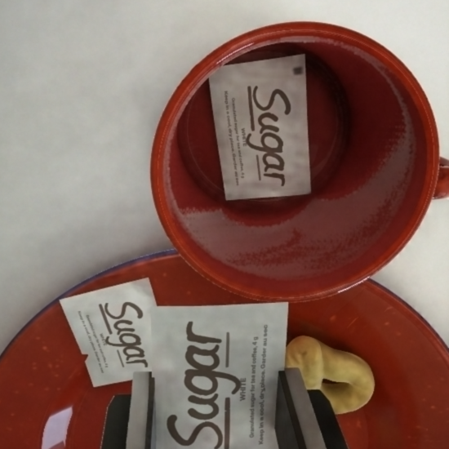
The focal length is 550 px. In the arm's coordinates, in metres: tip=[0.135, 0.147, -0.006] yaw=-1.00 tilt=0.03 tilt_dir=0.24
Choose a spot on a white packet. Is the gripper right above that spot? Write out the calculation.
White packet: at (241, 113)
Going straight down, the gripper lands at: (205, 270)
Error right in the image ≈ 0.015 m
Error up in the image ≈ 0.069 m
Image right, in the arm's axes = (cos(yaw), sin(yaw)) = (cos(-1.00), sin(-1.00)) = (0.540, -0.841)
Image up, in the arm's axes = (-sin(yaw), cos(yaw)) = (0.841, 0.540)
Move = error right · image right + error up · image up = 0.015 · (0.540, -0.841) + 0.069 · (0.841, 0.540) = (0.066, 0.025) m
Goal = tip + move = (0.135, 0.147) + (0.066, 0.025) = (0.201, 0.172) m
Distance to move = √(0.066² + 0.025²) = 0.071 m
Lined up (within 0.02 m)? 0.071 ≥ 0.02, so no
